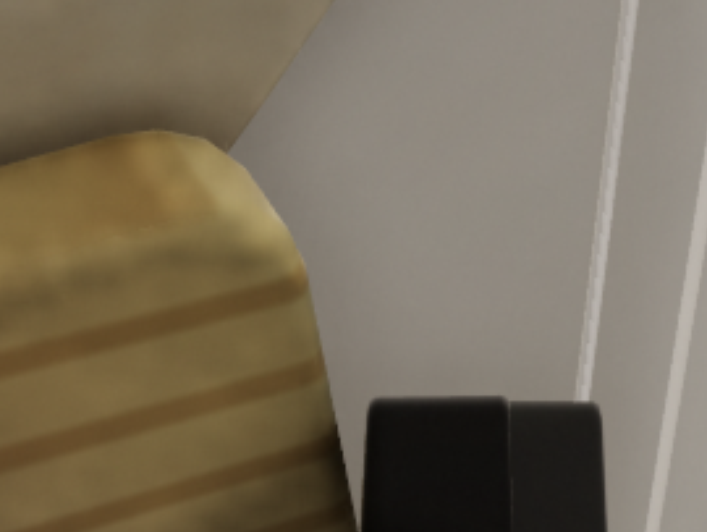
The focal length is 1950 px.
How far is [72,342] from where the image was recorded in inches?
3.37

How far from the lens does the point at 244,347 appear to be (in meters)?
0.091

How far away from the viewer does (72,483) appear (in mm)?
91

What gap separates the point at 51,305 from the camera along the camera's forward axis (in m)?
0.084

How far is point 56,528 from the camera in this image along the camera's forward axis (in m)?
0.093

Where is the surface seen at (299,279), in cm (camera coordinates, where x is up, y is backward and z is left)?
(-0.1, -9.0, 0.2)

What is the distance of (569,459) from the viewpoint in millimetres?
94

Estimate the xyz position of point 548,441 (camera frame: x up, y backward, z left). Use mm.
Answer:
(-9, -95, -9)

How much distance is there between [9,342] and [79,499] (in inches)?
0.45

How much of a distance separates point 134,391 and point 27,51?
1.6 centimetres

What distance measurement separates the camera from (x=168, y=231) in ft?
0.278

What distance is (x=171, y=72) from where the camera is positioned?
3.53 inches

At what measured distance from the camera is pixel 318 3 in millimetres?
91

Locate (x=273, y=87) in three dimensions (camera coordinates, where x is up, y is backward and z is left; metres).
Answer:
(0.008, -0.093, 0.004)

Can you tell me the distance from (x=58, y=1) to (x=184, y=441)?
0.022m
